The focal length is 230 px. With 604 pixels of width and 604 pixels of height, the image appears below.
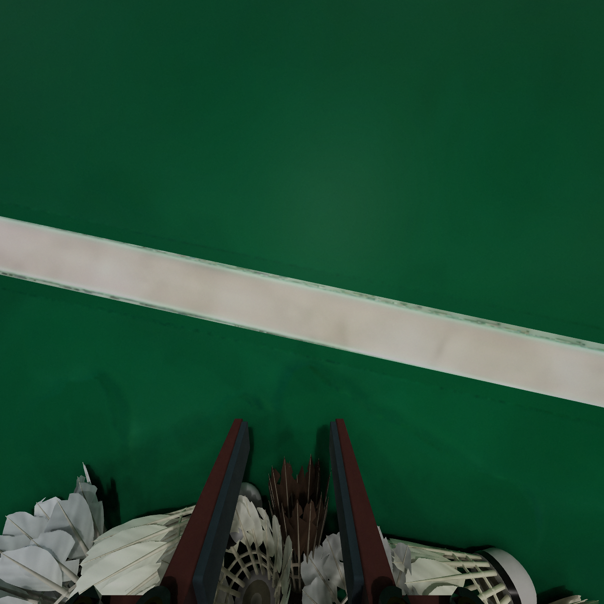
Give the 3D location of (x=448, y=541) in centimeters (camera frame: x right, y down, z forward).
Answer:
(9.6, 15.8, 15.1)

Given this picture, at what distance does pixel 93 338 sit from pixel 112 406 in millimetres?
50

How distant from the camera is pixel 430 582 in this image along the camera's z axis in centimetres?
11.8

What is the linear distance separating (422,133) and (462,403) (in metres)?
0.206

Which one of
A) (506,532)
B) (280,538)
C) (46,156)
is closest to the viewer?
(280,538)

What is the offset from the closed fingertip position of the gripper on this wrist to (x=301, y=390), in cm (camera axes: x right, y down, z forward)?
(0.7, -1.0, 3.4)

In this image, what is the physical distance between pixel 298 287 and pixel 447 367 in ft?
0.394

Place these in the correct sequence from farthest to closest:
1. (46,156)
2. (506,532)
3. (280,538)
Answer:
1. (46,156)
2. (506,532)
3. (280,538)

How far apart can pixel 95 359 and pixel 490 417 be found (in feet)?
0.925

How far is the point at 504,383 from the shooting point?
161mm

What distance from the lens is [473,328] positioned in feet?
0.540

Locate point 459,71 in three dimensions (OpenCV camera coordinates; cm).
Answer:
(12.9, -18.8, 18.6)

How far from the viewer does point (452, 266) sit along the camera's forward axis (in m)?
0.170

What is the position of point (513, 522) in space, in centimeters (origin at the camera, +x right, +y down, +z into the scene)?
(14.0, 14.6, 15.2)

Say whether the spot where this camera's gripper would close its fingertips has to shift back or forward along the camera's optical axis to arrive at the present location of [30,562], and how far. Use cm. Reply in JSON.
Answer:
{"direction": "back", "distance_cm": 1.9}

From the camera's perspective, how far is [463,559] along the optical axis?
0.474 feet

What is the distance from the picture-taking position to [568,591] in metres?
0.147

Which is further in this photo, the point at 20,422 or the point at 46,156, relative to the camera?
the point at 46,156

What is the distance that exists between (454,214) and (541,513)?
0.697 ft

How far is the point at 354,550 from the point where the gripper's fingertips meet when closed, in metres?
0.060

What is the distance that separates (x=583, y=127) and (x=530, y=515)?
0.289 m

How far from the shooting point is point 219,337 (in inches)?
6.52

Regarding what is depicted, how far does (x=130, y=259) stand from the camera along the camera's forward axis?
0.172 meters

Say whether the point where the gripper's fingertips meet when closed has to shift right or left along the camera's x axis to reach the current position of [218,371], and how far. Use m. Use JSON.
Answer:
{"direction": "left", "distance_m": 0.053}

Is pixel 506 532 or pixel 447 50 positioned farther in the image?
pixel 447 50

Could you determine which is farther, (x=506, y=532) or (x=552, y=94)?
(x=552, y=94)

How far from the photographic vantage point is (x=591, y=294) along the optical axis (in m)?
0.167
